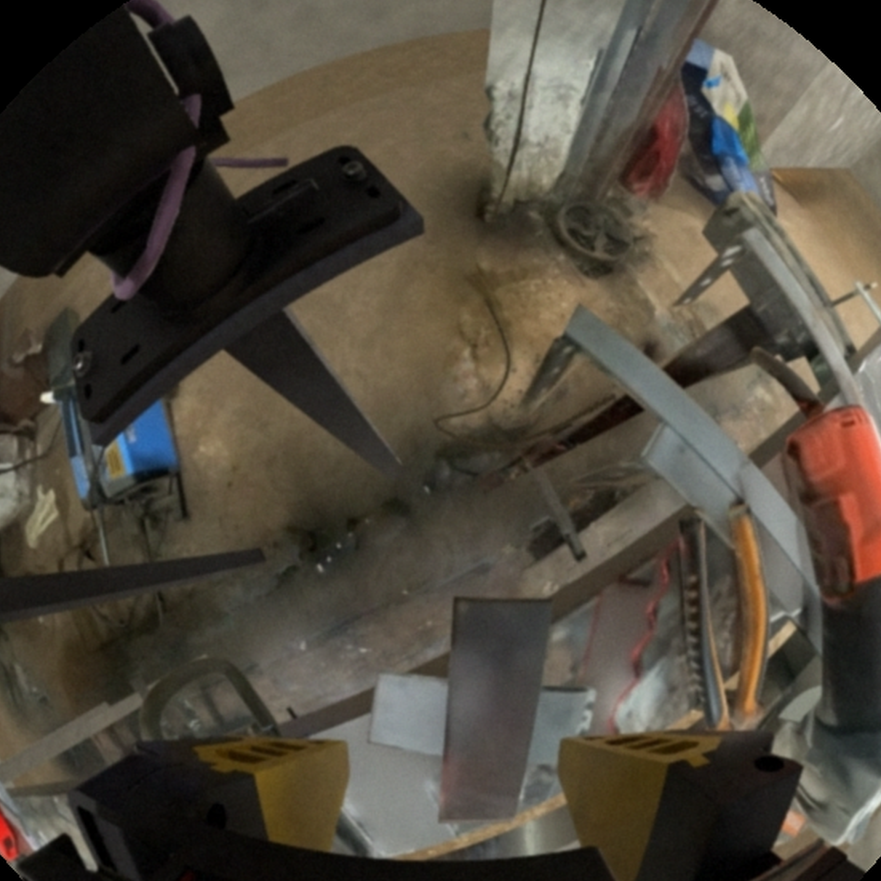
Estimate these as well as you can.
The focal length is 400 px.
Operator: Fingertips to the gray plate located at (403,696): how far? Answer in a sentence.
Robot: Measured from the fingertips, the gray plate located at (403,696) is 6.1 centimeters away.
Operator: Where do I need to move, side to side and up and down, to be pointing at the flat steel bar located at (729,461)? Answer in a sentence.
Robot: The end effector points straight at the flat steel bar located at (729,461) after shifting 14.3 centimeters to the right and 10.5 centimeters up.
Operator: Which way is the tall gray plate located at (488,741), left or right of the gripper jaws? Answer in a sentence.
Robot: With respect to the fingers, the tall gray plate located at (488,741) is located on the right.
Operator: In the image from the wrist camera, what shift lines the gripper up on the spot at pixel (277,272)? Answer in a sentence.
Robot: The sideways and vertical offset from the gripper's axis to the spot at pixel (277,272) is 7.9 centimeters to the left and 18.7 centimeters up.
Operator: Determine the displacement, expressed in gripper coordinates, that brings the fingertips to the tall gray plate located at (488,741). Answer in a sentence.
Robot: You'd move 1.7 centimeters to the right, 2.2 centimeters down and 5.3 centimeters forward.
